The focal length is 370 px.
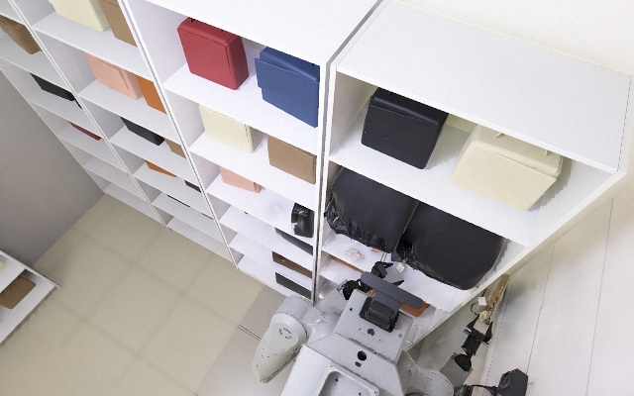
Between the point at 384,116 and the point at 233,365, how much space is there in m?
2.099

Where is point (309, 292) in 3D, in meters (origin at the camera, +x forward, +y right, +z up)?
(2.502, -0.050, -0.633)

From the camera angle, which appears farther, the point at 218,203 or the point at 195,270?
the point at 195,270

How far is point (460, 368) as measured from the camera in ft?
4.946

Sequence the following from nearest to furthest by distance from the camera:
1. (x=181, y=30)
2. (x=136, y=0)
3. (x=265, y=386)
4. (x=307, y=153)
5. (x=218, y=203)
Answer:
(x=136, y=0)
(x=181, y=30)
(x=307, y=153)
(x=218, y=203)
(x=265, y=386)

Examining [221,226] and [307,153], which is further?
[221,226]

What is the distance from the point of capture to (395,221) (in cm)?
124.4

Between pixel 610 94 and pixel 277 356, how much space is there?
44.85 inches

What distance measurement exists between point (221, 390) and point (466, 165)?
7.077 ft

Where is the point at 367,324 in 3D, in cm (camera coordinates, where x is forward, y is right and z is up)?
(102.4, 13.7, -34.6)

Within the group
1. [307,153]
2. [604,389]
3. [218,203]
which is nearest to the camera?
[604,389]

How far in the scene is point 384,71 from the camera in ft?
2.841

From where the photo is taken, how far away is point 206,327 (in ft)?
8.522

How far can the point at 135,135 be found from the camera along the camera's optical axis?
2.072 meters

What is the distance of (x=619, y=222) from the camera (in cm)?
110.7

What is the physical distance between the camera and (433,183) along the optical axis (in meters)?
1.120

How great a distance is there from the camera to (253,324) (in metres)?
2.616

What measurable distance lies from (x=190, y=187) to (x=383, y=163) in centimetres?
150.1

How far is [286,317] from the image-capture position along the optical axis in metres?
1.084

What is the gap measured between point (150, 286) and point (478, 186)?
2.473 meters

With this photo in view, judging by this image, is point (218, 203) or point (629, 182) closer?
point (629, 182)

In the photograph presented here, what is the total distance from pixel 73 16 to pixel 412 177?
1429 mm

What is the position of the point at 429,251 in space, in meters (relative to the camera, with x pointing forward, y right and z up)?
(1.249, 0.376, -0.180)
